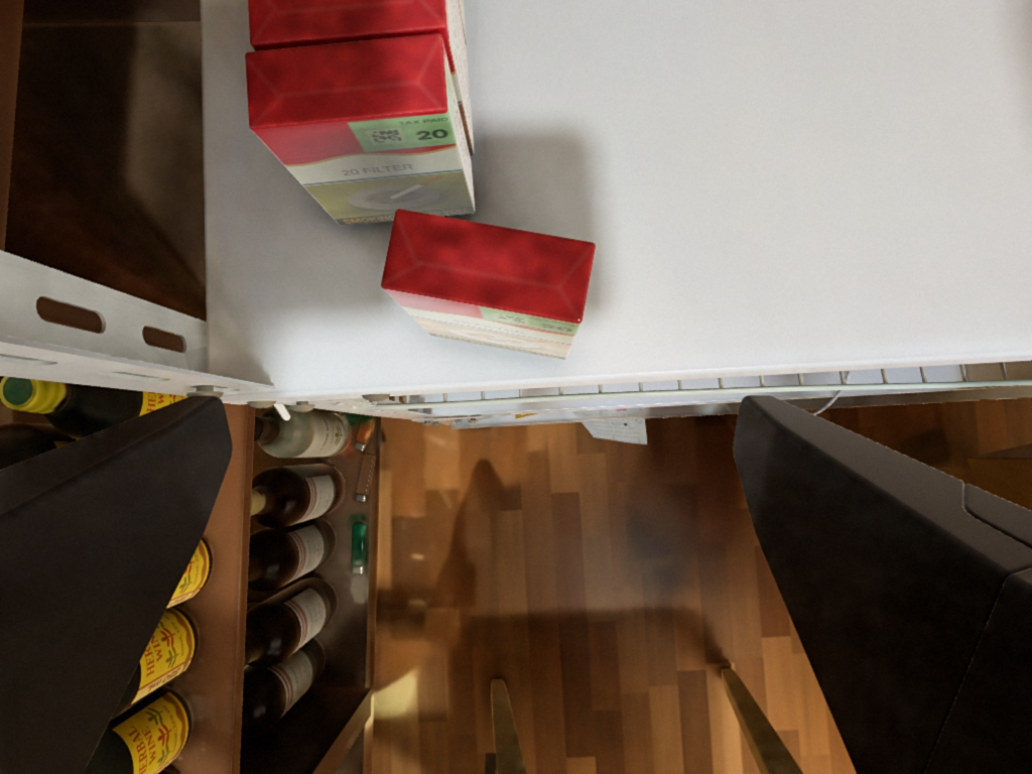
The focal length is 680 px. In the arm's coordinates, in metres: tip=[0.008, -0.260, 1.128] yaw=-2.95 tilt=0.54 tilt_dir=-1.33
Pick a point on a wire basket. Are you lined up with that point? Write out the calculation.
Wire basket: pixel (845, 385)
Where the gripper would land: (529, 436)
Offset right in the picture ≈ 0.201 m
Offset up in the picture ≈ 0.030 m
Picture right, in the arm's axes = (cos(yaw), sin(yaw)) = (cos(-2.95), sin(-2.95)) = (-0.982, -0.190)
Picture up, in the arm's axes = (-sin(yaw), cos(yaw)) = (0.190, -0.982)
Move = offset right * picture right + offset up * picture up = 0.201 * (-0.982, -0.190) + 0.030 * (0.190, -0.982) = (-0.192, -0.068) m
Target = tip + move = (0.008, -0.260) + (-0.192, -0.068) = (-0.184, -0.328) m
Length of the move = sqrt((-0.192)^2 + (-0.068)^2) = 0.204 m
Lined up (within 0.02 m)? 0.204 >= 0.02, so no
